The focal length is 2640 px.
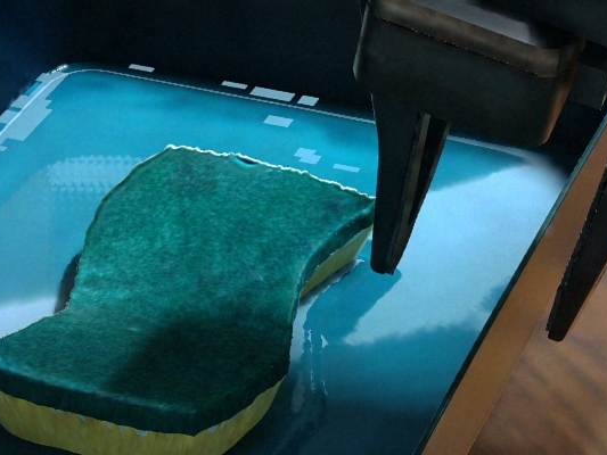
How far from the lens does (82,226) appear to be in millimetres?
709

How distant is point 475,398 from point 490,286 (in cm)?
7.5

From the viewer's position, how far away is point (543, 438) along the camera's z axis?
0.644 m

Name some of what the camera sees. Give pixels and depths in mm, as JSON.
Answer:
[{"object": "green sponge", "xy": [125, 355], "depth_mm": 621}]

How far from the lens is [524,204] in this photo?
2.371 ft

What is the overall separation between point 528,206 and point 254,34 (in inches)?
4.08

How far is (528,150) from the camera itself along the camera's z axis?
0.748 meters

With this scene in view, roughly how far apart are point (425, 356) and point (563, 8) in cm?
16.0

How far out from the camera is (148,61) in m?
0.785

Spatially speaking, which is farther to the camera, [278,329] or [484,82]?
[278,329]

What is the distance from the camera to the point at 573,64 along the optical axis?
0.529 m

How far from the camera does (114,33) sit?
78.6cm

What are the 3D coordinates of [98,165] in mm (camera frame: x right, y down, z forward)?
(-57, -17, 738)

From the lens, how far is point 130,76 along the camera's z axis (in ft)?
2.573

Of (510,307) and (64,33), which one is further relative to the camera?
(64,33)

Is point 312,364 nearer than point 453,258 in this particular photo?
Yes

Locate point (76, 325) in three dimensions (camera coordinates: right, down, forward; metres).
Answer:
(-0.055, 0.024, 0.635)

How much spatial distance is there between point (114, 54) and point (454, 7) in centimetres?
28.2
